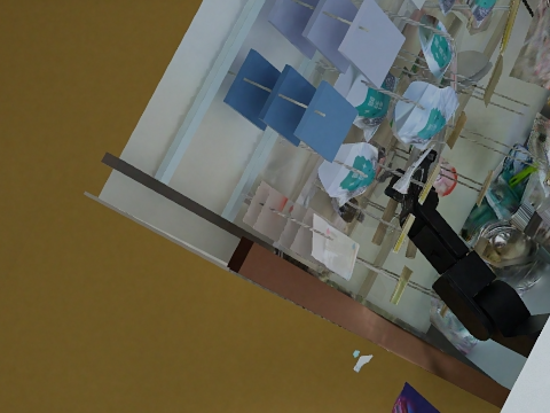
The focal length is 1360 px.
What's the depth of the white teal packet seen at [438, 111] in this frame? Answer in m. 2.71 metres
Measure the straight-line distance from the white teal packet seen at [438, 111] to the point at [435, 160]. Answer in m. 0.47 metres
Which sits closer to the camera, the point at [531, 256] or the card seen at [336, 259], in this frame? The card seen at [336, 259]
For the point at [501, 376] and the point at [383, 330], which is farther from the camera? The point at [501, 376]
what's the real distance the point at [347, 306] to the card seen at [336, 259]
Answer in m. 0.16 metres
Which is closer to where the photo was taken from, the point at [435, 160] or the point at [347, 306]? The point at [347, 306]
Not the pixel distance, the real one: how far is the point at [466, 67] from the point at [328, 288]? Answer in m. 0.86 metres
